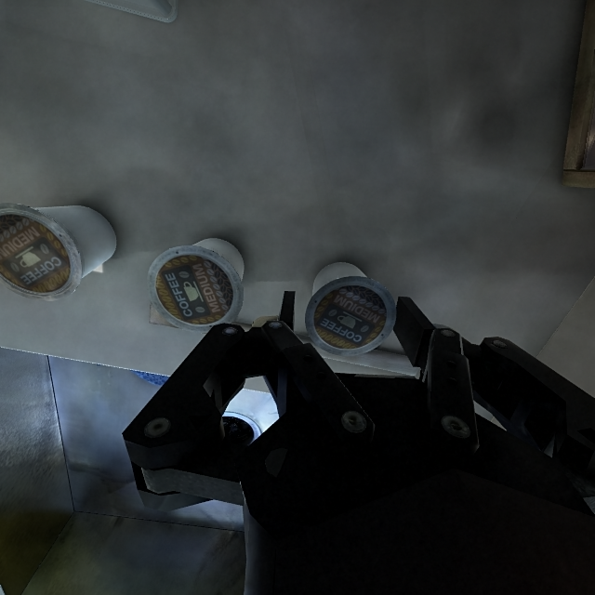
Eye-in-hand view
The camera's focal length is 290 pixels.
How far from the camera would you say the spot at pixel (109, 115) is? Tell me briefly.
=> Estimated at 15.6 centimeters.
What is the Euclidean distance between the spot at pixel (392, 302) and the spot at pixel (185, 428)? Tell me briefly.
=> Somewhere around 11.8 centimeters.
Tell me how far into the scene the spot at pixel (174, 206) sits, measured from the camera. Answer in a sentence.
=> Its depth is about 17.6 centimeters.
Estimate the true distance between the spot at pixel (206, 65) and the spot at pixel (298, 413). Tell me briefly.
=> About 17.2 centimeters.
For this photo, is the spot at pixel (206, 65) or the spot at pixel (185, 428) closer to the camera? Tell me briefly.
=> The spot at pixel (185, 428), by the look of it.
Could you estimate how far the spot at pixel (222, 350) is from the camera? Answer in a sentence.
=> It's about 10.4 centimeters away.
please estimate depth for the spot at pixel (392, 302)
Tell me briefly.
=> About 15.4 centimeters from the camera.
Work out how far the spot at pixel (298, 413) is from the camera's viewpoint. Tell me briefly.
=> About 8.4 centimeters from the camera.
